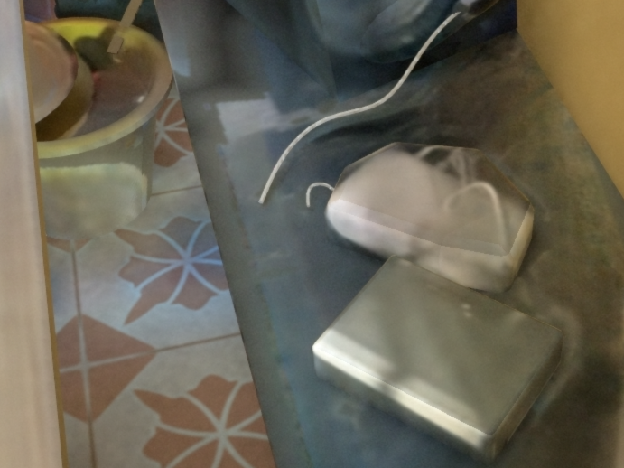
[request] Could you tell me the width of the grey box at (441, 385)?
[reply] 17.0 centimeters
